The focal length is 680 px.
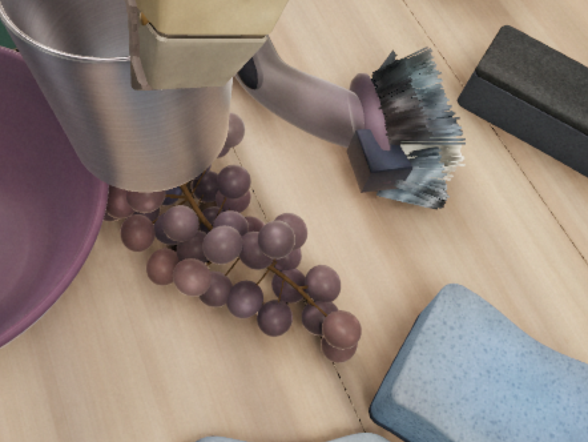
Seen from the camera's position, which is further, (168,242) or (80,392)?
(168,242)

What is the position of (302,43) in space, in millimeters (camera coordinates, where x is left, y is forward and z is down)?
(-5, 424, -112)

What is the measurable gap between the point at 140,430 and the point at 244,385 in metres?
0.05

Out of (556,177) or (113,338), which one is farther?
(556,177)

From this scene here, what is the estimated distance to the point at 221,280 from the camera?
32.4 centimetres

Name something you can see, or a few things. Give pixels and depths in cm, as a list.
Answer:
- grapes (242, 298): 32.0 cm
- dark block eraser (511, 91): 38.9 cm

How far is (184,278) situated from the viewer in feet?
1.02

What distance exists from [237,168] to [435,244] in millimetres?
118

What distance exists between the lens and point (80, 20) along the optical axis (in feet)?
0.76

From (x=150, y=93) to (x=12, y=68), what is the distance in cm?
15.4

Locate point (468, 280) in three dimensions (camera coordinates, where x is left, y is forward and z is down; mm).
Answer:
(-92, 367, 30)

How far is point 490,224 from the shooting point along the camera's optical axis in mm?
384

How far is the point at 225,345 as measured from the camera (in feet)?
1.08

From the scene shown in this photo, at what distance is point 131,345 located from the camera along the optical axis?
0.32 meters

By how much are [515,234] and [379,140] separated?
100mm

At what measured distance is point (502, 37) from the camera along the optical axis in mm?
403

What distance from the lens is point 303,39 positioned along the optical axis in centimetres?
42.6

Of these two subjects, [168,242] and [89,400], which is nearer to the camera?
[89,400]
